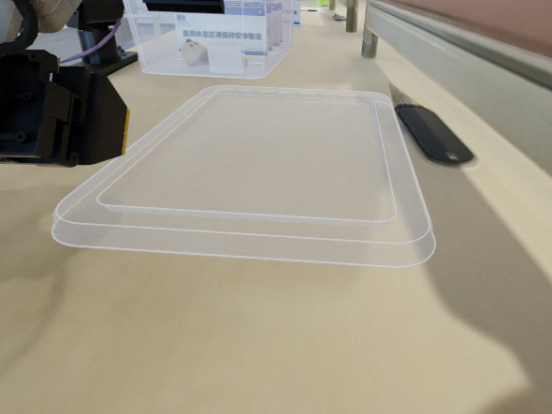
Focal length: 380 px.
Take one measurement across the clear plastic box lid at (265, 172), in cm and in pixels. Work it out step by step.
True size ≈ 28.7 cm
Edges: (109, 162), (418, 182)
Size in the image = √((418 − 109)² + (182 − 162)²) = 310 px
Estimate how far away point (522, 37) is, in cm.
27.3
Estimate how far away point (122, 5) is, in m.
0.704
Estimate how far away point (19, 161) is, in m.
0.215
